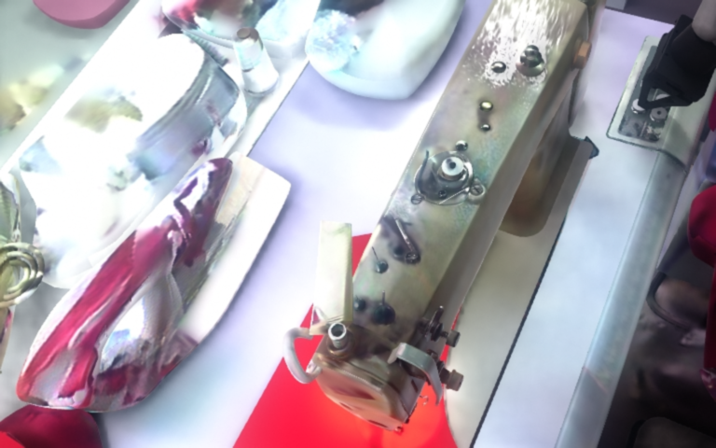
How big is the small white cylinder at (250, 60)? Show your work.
True span ≈ 11.8 cm
Edges: (236, 30), (268, 95)
Span in the image = √((268 - 236)² + (95 - 30)²) = 72 px
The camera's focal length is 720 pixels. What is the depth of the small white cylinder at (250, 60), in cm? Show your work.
Distance = focal length × true span / span in the image = 720 × 11.8 / 72 = 118.0 cm
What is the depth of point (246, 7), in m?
1.182
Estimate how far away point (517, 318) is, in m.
0.873
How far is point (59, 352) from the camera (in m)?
0.844
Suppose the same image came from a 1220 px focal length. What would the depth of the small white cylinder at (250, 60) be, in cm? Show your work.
Distance = focal length × true span / span in the image = 1220 × 11.8 / 72 = 199.9 cm
